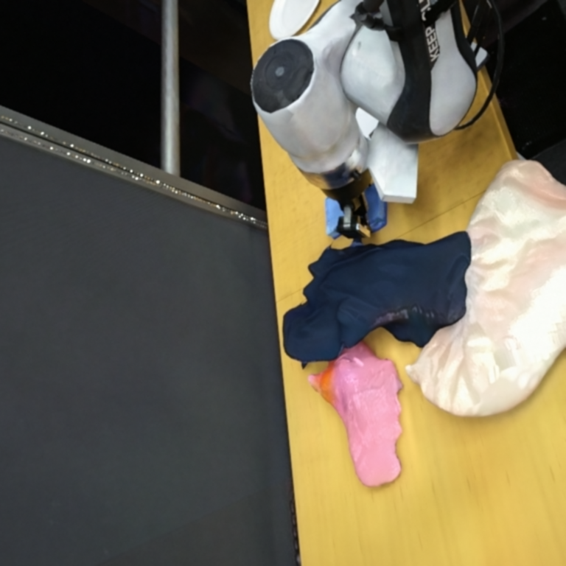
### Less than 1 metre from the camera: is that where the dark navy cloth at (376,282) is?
yes

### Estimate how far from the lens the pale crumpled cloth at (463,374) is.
0.570 metres

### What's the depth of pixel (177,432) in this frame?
0.753 metres

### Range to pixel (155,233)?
0.867 metres

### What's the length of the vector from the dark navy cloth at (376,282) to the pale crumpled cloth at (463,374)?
0.162 metres

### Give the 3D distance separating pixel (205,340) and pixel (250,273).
0.188 metres

